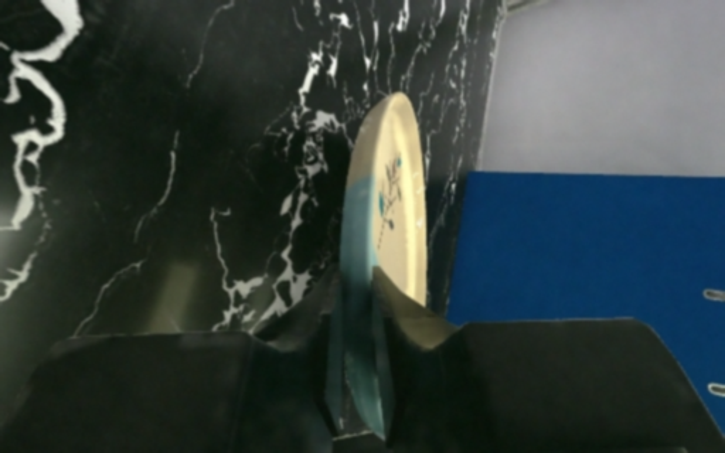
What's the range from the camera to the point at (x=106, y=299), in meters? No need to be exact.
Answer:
0.14 meters.
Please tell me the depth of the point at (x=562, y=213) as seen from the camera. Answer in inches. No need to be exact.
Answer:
14 inches.
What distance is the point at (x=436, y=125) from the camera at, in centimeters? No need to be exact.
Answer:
36 centimeters.
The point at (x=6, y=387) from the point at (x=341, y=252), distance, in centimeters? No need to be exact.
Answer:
13 centimeters.
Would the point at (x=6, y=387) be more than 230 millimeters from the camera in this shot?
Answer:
No.
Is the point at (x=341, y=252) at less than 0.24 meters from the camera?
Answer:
Yes.
